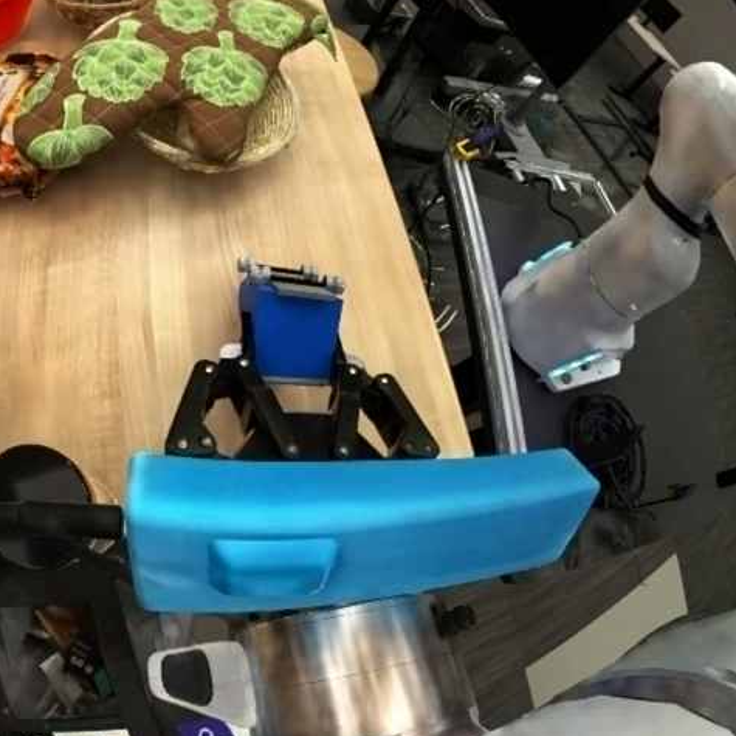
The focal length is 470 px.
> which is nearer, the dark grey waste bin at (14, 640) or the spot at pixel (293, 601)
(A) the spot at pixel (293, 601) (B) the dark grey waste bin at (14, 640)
(A)
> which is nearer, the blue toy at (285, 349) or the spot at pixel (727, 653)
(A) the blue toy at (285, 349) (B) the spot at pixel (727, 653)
(B)
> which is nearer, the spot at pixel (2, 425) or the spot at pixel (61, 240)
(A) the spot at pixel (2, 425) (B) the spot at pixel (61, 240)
(A)
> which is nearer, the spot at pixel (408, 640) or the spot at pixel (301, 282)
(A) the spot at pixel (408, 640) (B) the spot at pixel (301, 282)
(A)
